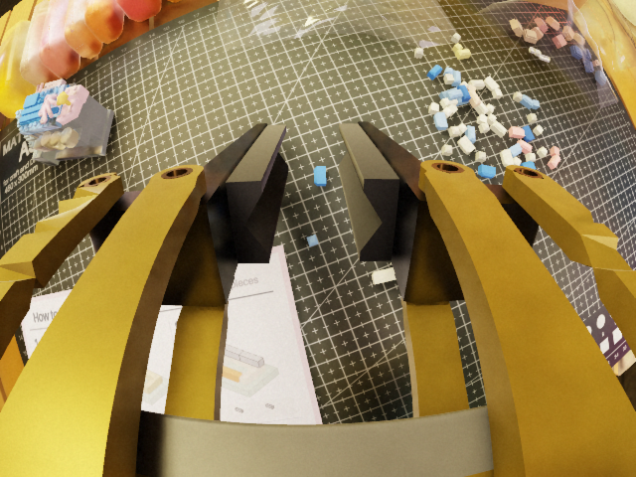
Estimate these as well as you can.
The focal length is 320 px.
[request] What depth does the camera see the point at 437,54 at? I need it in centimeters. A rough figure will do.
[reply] 15 centimeters.
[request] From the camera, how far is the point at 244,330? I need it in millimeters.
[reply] 135 millimeters.
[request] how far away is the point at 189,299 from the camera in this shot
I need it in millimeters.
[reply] 61 millimeters.
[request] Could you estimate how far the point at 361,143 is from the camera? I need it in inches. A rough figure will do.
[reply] 4 inches.
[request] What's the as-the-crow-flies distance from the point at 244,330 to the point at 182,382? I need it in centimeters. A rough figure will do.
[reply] 9 centimeters.
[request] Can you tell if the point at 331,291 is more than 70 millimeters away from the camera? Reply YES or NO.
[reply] YES.
